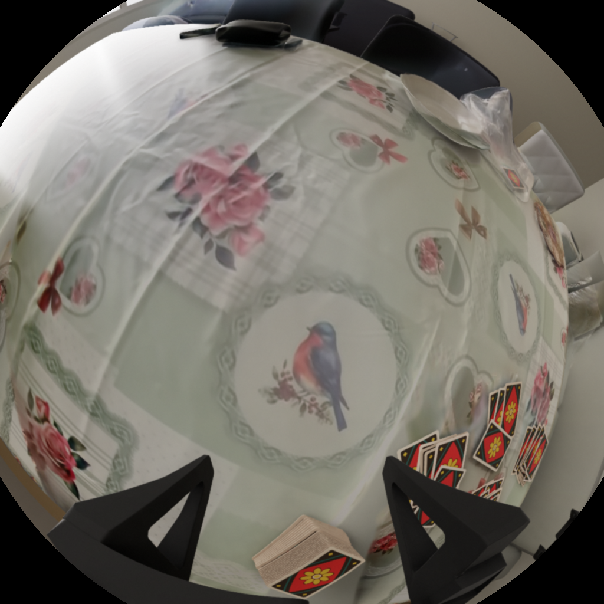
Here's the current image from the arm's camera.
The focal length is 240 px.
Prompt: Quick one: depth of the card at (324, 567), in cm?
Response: 12.3 centimetres

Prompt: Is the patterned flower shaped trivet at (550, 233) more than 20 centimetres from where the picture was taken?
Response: Yep

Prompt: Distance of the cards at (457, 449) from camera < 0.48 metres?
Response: Yep

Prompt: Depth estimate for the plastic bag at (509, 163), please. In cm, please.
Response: 34.8 centimetres

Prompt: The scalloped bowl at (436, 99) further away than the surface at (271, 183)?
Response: Yep

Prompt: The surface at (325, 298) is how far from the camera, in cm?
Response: 20.5 centimetres

